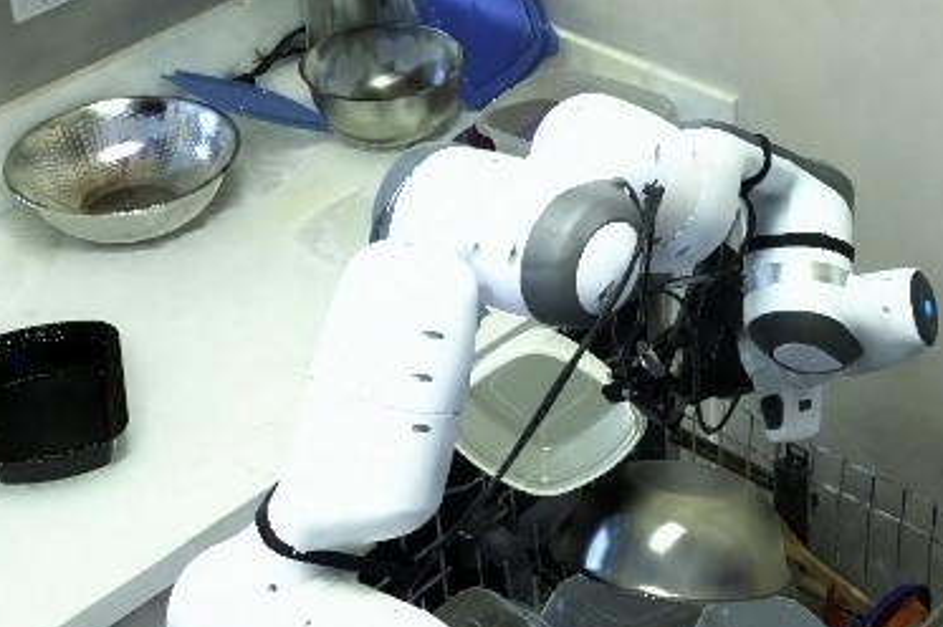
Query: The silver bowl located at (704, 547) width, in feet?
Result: I'd say 0.8 ft.
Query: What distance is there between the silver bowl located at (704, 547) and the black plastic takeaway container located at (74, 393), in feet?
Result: Straight line: 2.2 ft.
